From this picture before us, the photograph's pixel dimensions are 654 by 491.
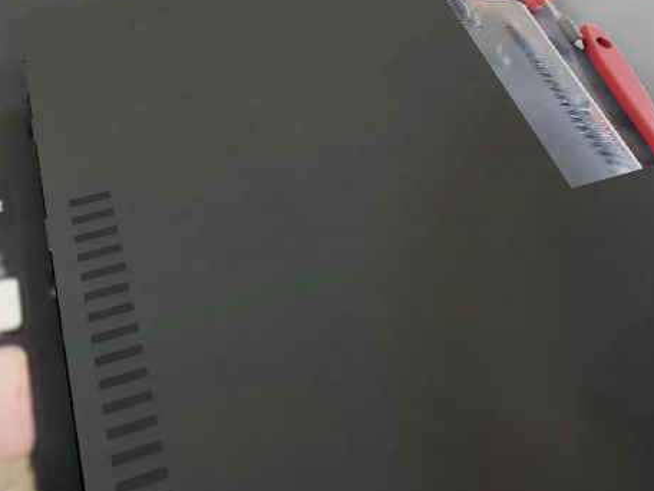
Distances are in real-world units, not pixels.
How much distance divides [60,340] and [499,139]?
0.362 feet

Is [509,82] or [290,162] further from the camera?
[509,82]

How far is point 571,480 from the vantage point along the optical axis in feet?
0.392

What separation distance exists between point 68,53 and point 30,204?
4.1 cm

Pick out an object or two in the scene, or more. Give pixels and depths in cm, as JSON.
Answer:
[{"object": "red handled brush", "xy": [604, 58], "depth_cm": 34.9}]

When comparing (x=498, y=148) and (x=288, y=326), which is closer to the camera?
(x=288, y=326)

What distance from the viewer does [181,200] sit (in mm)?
133

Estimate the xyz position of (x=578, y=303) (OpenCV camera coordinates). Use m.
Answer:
(0.048, 0.010, 0.134)

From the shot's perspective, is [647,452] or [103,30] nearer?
[647,452]

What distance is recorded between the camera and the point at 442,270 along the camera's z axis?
0.438ft

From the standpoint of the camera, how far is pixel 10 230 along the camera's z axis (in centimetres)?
15.6

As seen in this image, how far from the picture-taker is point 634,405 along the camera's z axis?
0.415 ft

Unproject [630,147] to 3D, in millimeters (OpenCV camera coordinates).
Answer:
(146, -50, 324)

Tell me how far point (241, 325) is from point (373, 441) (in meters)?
0.030

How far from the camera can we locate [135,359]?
4.66 inches

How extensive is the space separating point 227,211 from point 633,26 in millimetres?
356

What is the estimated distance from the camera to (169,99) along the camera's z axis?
144 millimetres

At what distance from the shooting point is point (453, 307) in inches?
5.13
